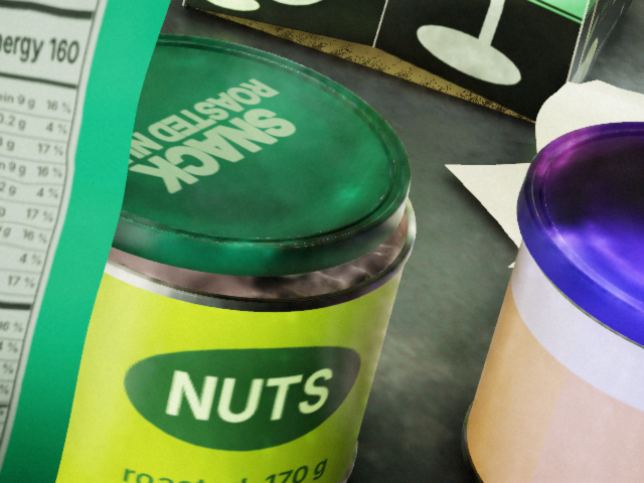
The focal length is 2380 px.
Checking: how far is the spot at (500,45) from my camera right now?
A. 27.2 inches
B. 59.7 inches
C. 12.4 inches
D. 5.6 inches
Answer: A
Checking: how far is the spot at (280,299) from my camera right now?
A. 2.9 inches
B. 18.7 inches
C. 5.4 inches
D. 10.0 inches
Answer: B
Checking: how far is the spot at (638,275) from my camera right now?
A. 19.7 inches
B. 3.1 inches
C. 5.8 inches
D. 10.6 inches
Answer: A
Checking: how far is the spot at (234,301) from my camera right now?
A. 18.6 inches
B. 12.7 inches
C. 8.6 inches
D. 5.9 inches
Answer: A
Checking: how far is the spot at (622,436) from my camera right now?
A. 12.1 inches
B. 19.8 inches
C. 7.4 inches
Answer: B
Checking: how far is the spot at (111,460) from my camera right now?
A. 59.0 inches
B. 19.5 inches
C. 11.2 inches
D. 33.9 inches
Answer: B
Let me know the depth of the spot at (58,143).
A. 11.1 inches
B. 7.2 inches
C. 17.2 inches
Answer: C
